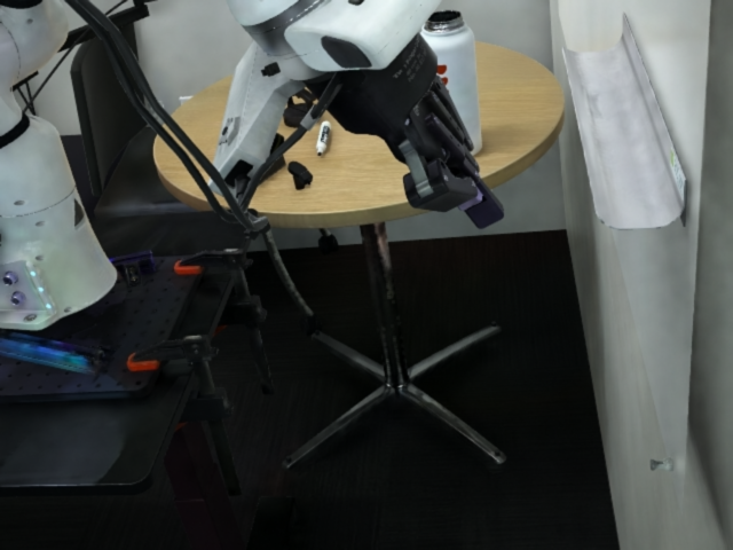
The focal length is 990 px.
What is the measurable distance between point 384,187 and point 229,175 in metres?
0.996

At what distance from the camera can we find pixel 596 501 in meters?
1.875

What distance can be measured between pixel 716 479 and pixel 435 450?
1.287 meters

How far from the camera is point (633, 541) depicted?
147.1 centimetres

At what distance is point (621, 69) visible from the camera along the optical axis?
2.852 ft

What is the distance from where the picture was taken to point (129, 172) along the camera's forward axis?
2430 millimetres

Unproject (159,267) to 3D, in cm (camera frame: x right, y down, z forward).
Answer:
(-29.6, -1.1, 141.0)

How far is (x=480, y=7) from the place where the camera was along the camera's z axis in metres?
2.400

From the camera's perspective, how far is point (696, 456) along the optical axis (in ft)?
2.817

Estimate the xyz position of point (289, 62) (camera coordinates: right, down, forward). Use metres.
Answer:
(-0.045, -0.124, 0.577)

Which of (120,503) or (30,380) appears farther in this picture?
(120,503)

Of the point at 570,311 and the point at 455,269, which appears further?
the point at 455,269

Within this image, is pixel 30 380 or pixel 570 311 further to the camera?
pixel 570 311

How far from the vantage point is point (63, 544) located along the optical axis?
6.441 feet

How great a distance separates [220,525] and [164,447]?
1.452 ft

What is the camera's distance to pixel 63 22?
3.910 ft

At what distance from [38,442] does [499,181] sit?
822 mm
